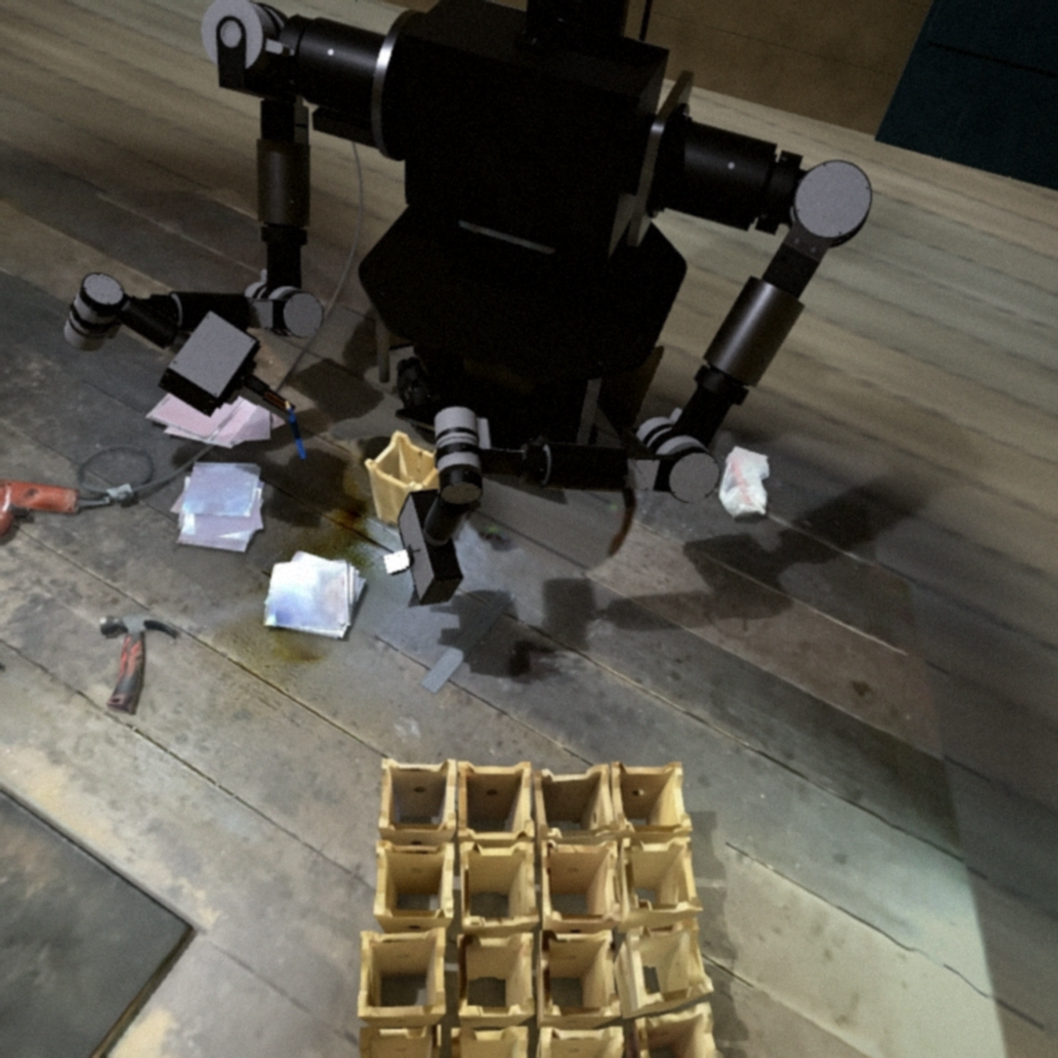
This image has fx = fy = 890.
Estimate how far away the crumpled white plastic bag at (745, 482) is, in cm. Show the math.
Real span ≈ 8.2 cm
Endpoints: (720, 482), (761, 482)
Apparent span = 761 - 720 = 41 px
Depth = focal length * real span / apparent span = 890 * 8.2 / 41 = 178.0 cm
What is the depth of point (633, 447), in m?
1.306
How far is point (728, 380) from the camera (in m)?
1.219
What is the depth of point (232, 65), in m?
1.289
